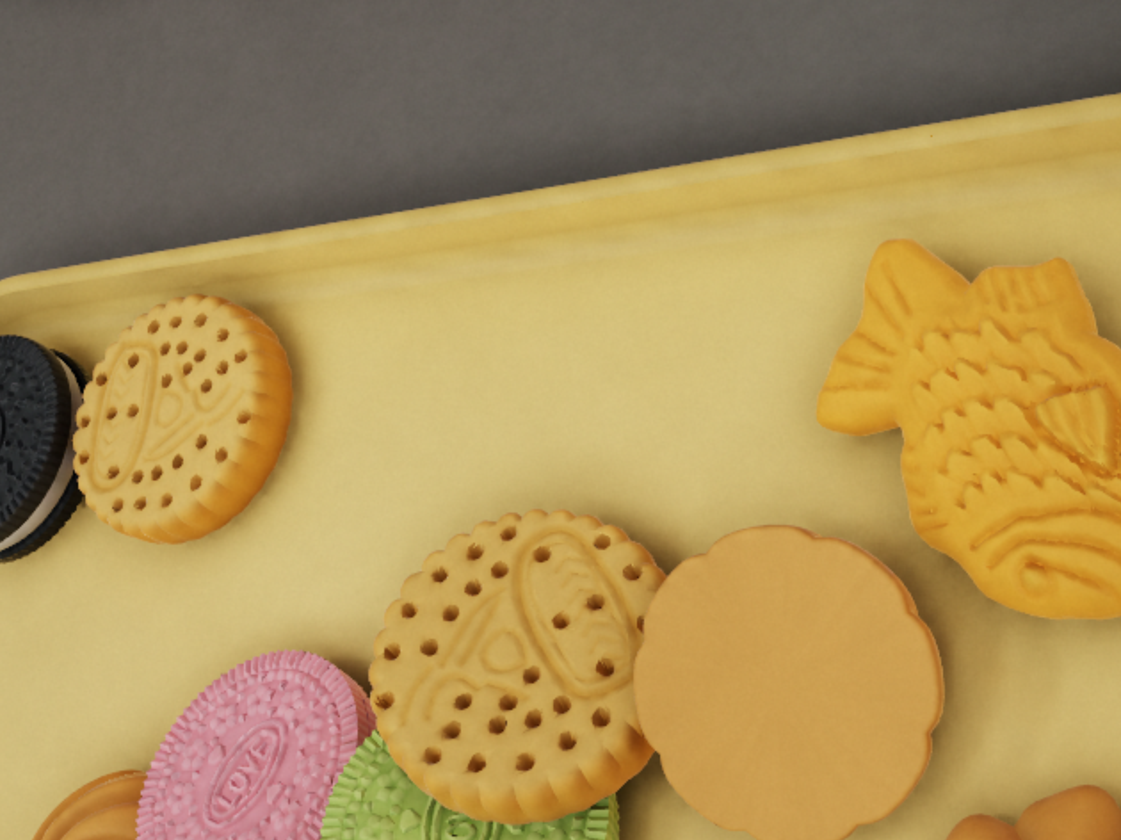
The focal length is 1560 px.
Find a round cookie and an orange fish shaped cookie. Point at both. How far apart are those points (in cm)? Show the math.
Round cookie: pixel (826, 662), depth ≈ 20.5 cm
Orange fish shaped cookie: pixel (1027, 429), depth ≈ 20.4 cm
Difference in the image plane ≈ 4.0 cm
Depth difference = 20.5 - 20.4 = 0.1 cm
Distance = √(difference in the image plane² + depth difference²) = √(4.0² + 0.1²) = 4.0 cm
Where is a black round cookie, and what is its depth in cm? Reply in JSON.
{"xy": [2, 449], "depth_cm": 31.4}
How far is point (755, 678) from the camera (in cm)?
20.9
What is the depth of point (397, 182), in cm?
30.7
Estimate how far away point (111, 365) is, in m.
0.309
